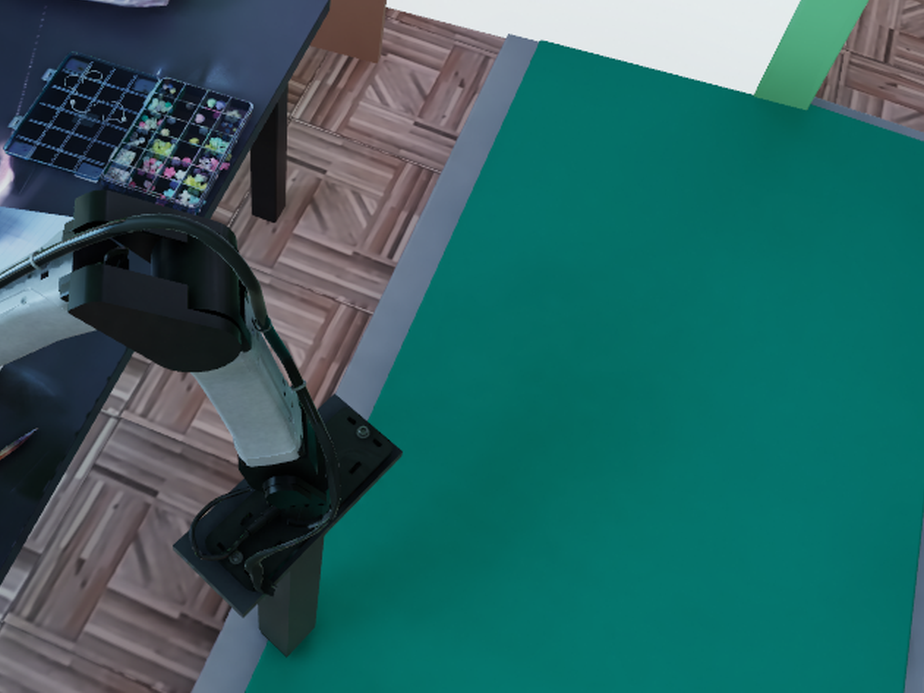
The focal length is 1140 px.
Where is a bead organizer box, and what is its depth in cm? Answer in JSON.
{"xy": [109, 142], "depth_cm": 137.5}
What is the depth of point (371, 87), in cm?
206.6
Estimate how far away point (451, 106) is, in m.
2.055
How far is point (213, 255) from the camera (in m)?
0.797
